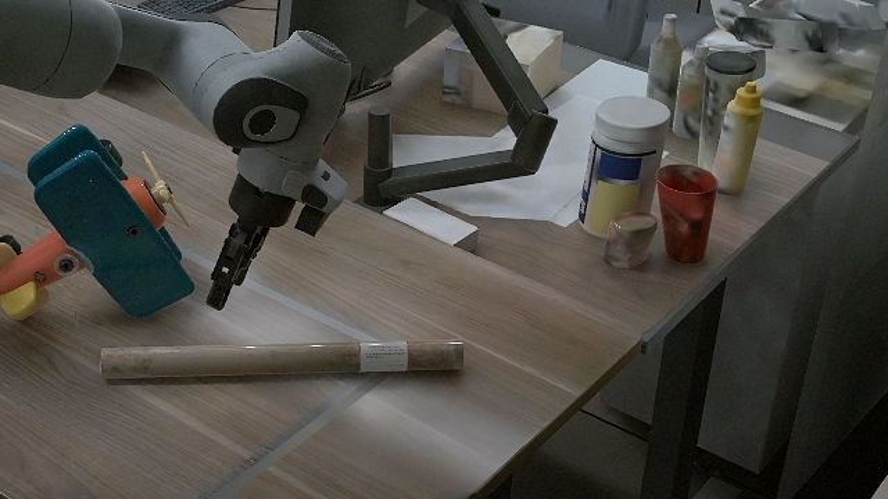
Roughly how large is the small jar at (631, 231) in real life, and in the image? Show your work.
Actual span ≈ 8.5 cm
Opposite edges: (619, 267), (638, 212)
Span in pixels = √((638 − 619)² + (267 − 212)²) = 58 px
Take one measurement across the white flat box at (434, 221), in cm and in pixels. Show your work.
Actual span ≈ 14.1 cm
Opposite edges: (394, 205), (477, 240)
Span in pixels = √((477 − 394)² + (240 − 205)²) = 90 px
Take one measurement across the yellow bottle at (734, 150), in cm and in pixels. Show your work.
Actual span ≈ 19.5 cm
Opposite edges: (724, 195), (752, 81)
Span in pixels = √((752 − 724)² + (195 − 81)²) = 117 px
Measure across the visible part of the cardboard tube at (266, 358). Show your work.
Actual span ≈ 44.7 cm
Opposite edges: (100, 363), (463, 353)
Span in pixels = √((463 − 100)² + (363 − 353)²) = 363 px
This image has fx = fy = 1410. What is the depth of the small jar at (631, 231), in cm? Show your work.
Depth = focal length × actual span / span in pixels = 1410 × 8.5 / 58 = 206.6 cm
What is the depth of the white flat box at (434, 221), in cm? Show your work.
Depth = focal length × actual span / span in pixels = 1410 × 14.1 / 90 = 220.9 cm
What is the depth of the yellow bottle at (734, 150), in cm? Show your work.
Depth = focal length × actual span / span in pixels = 1410 × 19.5 / 117 = 235.0 cm
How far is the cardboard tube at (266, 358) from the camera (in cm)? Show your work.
Depth = focal length × actual span / span in pixels = 1410 × 44.7 / 363 = 173.6 cm
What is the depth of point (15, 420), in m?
1.671
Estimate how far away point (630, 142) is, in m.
2.044
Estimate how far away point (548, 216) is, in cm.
217.8
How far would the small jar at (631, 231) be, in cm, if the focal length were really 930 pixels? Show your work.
Depth = focal length × actual span / span in pixels = 930 × 8.5 / 58 = 136.3 cm
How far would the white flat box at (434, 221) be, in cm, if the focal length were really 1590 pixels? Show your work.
Depth = focal length × actual span / span in pixels = 1590 × 14.1 / 90 = 249.1 cm
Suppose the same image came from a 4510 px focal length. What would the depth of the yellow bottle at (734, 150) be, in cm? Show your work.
Depth = focal length × actual span / span in pixels = 4510 × 19.5 / 117 = 751.7 cm
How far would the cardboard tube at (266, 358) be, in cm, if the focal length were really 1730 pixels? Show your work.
Depth = focal length × actual span / span in pixels = 1730 × 44.7 / 363 = 213.0 cm
